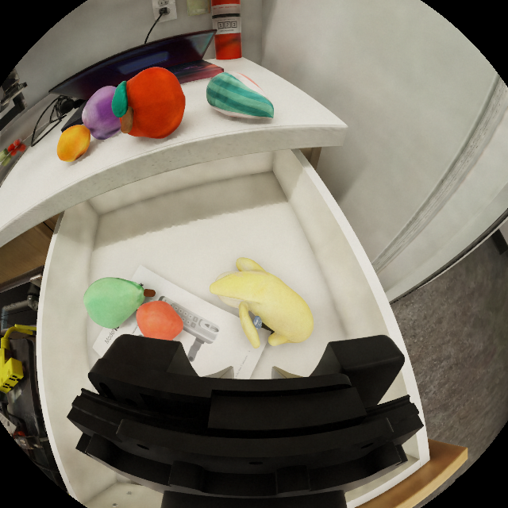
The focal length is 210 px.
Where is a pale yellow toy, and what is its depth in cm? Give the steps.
Position in the image: (268, 301)
Edges: (240, 323), (288, 286)
Size in the image = √((288 - 240)² + (323 - 286)²) = 61 px
Physical size ≈ 6.5 cm
Distance from the camera = focal length × physical size / size in the image = 210 × 6.5 / 61 = 22.4 cm
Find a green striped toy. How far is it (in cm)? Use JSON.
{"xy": [244, 102], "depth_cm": 16.2}
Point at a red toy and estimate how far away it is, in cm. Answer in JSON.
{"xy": [160, 321], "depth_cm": 19.7}
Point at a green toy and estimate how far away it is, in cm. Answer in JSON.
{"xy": [120, 304], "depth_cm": 21.2}
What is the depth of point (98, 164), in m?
0.17
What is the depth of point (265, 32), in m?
0.39
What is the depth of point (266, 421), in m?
0.03
